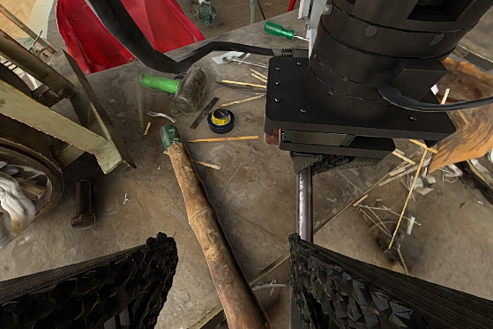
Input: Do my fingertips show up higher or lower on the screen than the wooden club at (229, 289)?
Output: The fingertips are higher in the 2D image.
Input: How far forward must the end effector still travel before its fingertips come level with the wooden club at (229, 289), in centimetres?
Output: About 10.7 centimetres, forward only.
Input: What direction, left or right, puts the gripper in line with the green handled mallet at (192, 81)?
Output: It's left for the green handled mallet at (192, 81).
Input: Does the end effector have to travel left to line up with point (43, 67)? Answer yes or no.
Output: yes
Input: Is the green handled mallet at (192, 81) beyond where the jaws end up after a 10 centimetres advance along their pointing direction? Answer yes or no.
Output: yes
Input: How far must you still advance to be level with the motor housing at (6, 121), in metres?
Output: It's 0.138 metres.
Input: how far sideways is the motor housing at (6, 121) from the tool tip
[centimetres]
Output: 26.8 centimetres left, approximately.
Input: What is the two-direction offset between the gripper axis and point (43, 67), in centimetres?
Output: The gripper should go 31.1 centimetres left and 15.9 centimetres up.
